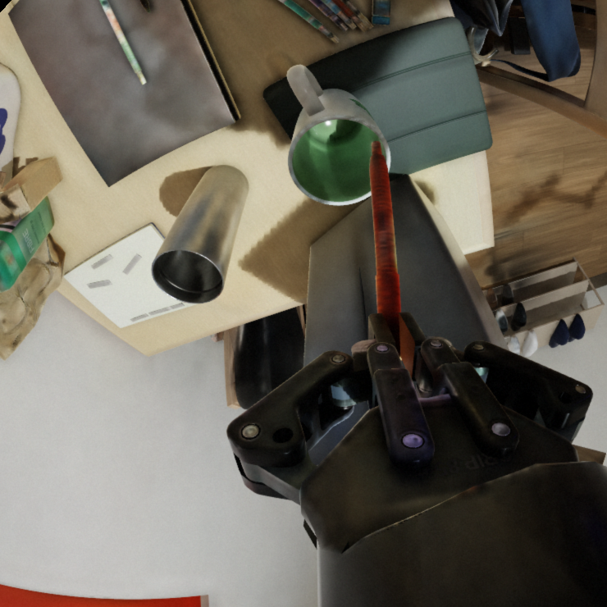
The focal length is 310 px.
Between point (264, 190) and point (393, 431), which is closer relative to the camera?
point (393, 431)

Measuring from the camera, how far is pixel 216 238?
309 mm

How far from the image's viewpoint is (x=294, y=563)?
1.005 metres

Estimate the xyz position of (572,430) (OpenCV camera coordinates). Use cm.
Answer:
(9.0, 4.2, 7.1)

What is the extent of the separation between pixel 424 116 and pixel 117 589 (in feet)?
3.510

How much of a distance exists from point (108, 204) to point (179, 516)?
0.791 m

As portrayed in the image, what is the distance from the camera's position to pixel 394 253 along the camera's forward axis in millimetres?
169

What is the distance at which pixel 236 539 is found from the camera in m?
0.825

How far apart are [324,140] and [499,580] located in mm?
405

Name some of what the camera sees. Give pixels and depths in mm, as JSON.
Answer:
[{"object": "red pen", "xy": [382, 206], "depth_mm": 172}, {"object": "steel tumbler", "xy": [208, 254], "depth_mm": 290}, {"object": "white mug", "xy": [334, 143], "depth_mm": 352}, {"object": "shoe rack", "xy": [547, 298], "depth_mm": 1428}, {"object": "dark grey laptop", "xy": [113, 104], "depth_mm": 299}, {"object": "wooden furniture", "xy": [604, 92], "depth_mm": 194}]

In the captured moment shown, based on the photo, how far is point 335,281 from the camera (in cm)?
39.7

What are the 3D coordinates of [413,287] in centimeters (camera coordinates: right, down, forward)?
(10.3, -1.6, 28.2)

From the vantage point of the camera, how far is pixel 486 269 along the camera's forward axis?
1558 millimetres

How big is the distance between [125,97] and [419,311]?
0.427m

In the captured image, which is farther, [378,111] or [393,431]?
[378,111]

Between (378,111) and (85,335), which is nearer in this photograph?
(378,111)

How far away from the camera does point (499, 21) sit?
0.235 metres

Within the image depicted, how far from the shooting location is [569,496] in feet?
0.088
